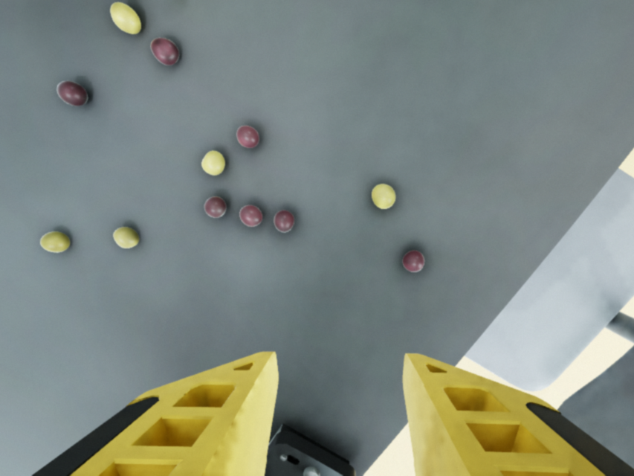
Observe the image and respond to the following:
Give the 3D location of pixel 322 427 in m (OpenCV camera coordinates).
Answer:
(0.006, 0.151, 0.207)

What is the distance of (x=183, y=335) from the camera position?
8.22 inches

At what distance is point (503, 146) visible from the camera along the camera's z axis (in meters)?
0.15

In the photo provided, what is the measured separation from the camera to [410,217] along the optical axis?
0.555 feet

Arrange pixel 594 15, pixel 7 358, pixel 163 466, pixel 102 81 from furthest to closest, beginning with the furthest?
pixel 7 358 > pixel 102 81 > pixel 594 15 > pixel 163 466

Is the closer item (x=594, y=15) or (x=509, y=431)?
(x=509, y=431)

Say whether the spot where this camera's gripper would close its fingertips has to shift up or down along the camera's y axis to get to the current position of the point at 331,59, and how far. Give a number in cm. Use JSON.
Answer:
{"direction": "up", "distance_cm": 15.2}

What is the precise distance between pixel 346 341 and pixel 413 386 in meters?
0.12

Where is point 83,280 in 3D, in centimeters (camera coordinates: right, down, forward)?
(-17.7, 3.2, 21.2)

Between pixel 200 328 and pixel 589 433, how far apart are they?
54.0cm

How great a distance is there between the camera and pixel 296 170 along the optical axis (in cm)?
17.4

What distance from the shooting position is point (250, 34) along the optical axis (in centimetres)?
16.3

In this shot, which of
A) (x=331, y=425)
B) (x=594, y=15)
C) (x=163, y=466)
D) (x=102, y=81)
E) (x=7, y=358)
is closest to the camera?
(x=163, y=466)

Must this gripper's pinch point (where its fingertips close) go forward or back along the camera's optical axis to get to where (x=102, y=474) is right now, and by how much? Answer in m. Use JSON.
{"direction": "back", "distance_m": 0.045}

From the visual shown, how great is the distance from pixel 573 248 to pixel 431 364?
531 mm

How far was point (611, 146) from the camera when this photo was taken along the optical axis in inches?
5.71

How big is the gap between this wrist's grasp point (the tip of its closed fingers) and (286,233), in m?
0.11

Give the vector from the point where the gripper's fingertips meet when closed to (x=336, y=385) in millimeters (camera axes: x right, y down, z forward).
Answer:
(8, 72, 112)

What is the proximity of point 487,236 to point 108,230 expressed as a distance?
0.27 meters

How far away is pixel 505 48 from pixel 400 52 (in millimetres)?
60

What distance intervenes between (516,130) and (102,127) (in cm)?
27.1

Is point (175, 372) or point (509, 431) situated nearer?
point (509, 431)

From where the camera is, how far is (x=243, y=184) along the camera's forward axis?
0.18 meters

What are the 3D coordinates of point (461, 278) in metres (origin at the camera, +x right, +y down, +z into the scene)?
(0.101, 0.028, 0.171)

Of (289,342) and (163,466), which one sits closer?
(163,466)

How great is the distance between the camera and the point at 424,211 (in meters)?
0.17

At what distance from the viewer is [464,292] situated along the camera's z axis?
17.3 cm
